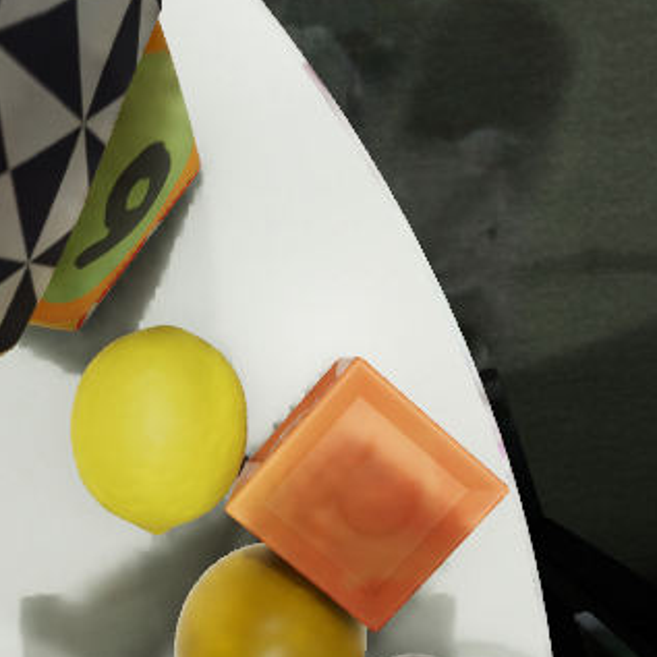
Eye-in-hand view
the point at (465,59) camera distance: 97.1 centimeters
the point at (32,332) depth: 17.3 centimeters
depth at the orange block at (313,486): 12.6 centimeters
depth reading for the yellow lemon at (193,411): 12.6 centimeters
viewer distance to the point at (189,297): 17.8 centimeters
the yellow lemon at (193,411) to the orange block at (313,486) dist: 3.7 centimeters
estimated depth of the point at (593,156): 97.4 centimeters
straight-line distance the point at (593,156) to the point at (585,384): 39.7 centimeters
